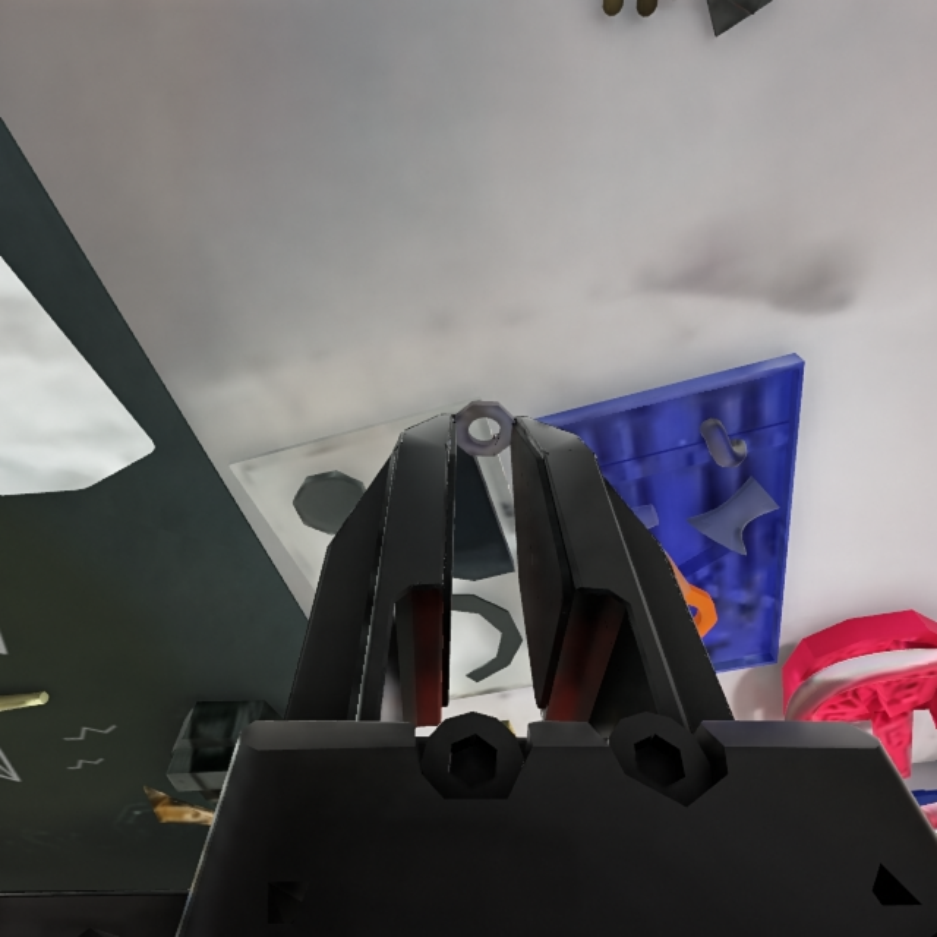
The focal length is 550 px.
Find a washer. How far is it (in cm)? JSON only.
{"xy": [476, 445], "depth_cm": 10.8}
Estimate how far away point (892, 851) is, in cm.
2.5
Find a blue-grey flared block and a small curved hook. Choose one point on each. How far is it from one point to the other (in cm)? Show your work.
Blue-grey flared block: at (725, 532), depth ≈ 15.3 cm
Small curved hook: at (725, 451), depth ≈ 14.2 cm
Difference across the image ≈ 2.3 cm
Depth difference = 15.3 - 14.2 = 1.1 cm
Distance = sqrt(difference across the image^2 + depth difference^2) = sqrt(2.3^2 + 1.1^2) = 2.5 cm
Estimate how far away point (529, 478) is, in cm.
8.3
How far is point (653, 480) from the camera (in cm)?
15.9
